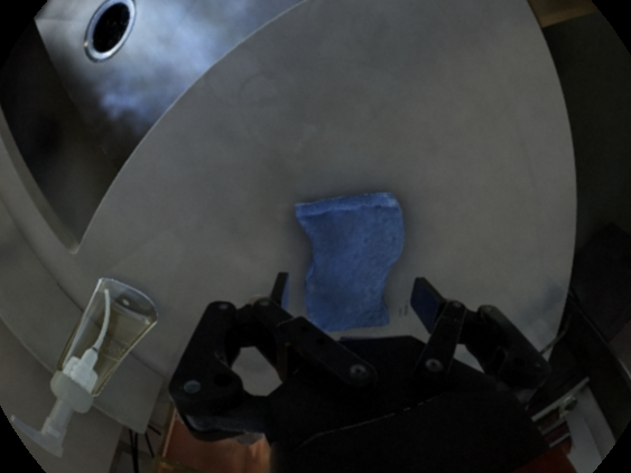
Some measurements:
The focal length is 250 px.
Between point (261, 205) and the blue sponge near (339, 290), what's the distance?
roughly 0.082 m
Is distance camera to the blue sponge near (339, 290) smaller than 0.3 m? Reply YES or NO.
YES
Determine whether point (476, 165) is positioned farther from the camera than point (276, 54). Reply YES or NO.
YES
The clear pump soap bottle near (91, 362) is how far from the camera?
Close to 0.124 m.
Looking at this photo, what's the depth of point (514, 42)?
I'd estimate 0.098 m.
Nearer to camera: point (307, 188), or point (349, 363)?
That would be point (349, 363).
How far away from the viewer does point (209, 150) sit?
The camera is 0.144 m from point (209, 150).
